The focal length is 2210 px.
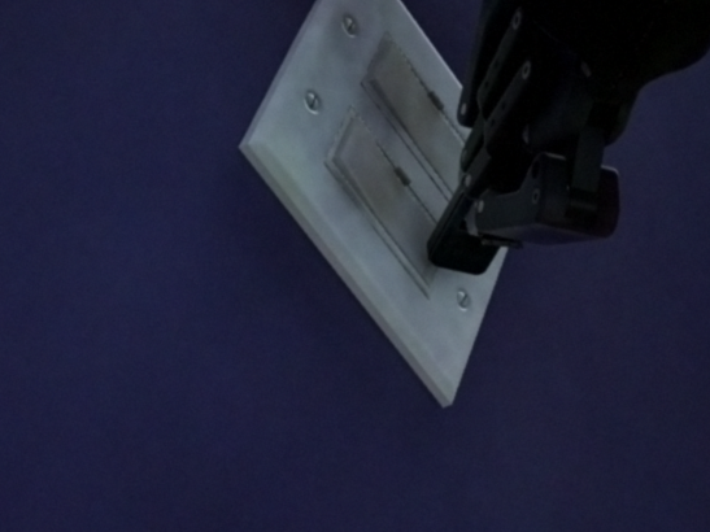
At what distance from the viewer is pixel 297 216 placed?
746 millimetres

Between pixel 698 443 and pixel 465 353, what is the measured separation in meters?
0.18

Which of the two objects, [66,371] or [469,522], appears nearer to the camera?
[66,371]

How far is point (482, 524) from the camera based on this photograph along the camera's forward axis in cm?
79.4

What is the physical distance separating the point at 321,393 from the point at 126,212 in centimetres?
10.0

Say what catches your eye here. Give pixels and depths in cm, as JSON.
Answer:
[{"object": "light switch", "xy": [301, 151], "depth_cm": 75.1}, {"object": "rocker", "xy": [353, 147], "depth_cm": 77.1}]

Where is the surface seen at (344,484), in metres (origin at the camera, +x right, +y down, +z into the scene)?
(-0.003, 0.073, 0.736)

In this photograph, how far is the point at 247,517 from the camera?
0.69 metres

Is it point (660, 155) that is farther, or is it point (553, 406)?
point (660, 155)

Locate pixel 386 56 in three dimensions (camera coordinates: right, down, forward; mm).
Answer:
(11, -76, 804)

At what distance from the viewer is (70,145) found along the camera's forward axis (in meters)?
0.67

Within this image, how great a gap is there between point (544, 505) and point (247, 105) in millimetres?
198

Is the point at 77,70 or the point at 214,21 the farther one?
the point at 214,21

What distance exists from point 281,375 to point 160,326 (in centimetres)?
5.7

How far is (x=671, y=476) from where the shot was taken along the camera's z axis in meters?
0.91

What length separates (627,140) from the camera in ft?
3.13

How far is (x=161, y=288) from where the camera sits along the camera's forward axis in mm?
688

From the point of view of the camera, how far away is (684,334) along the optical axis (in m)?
0.95
